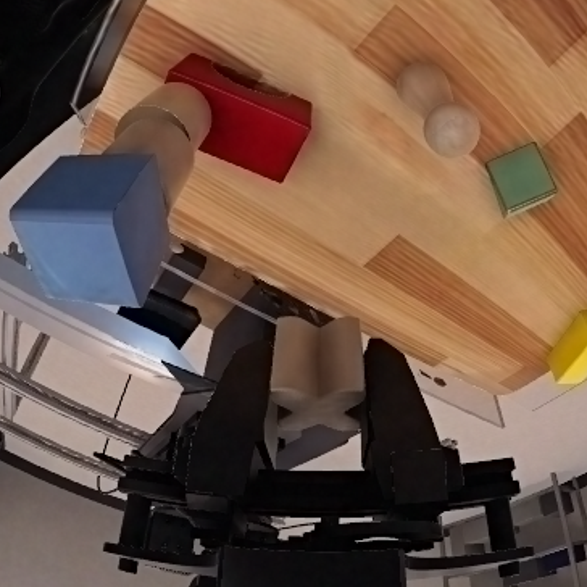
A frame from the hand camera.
Q: Distance of the blue block at (78,221) from the lens (inches)? Return JSON.
A: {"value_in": 3.1}
Q: Distance of the green block at (510,184) from the lens (inches)? Return JSON.
A: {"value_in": 7.0}
Q: Distance of the plain wooden cylinder at (183,97) from the lens (inches)? Return JSON.
A: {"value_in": 5.1}
Q: Distance of the surface at (294,487) from the lens (inches)? Return JSON.
A: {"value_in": 3.7}
Q: Distance of the surface at (386,344) from the lens (inches)? Return JSON.
A: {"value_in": 4.5}
